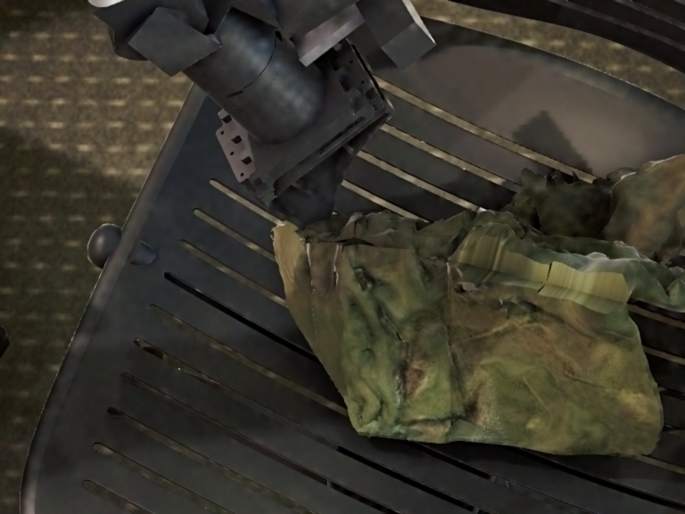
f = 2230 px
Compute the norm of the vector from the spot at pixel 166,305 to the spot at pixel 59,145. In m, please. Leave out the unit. 0.64
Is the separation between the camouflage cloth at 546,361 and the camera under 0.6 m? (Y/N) N
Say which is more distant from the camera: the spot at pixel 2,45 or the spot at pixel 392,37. spot at pixel 2,45
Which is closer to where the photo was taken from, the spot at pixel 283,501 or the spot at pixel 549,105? spot at pixel 549,105
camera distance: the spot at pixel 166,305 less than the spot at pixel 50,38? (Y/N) Y
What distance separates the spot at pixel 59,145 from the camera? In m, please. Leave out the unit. 2.04
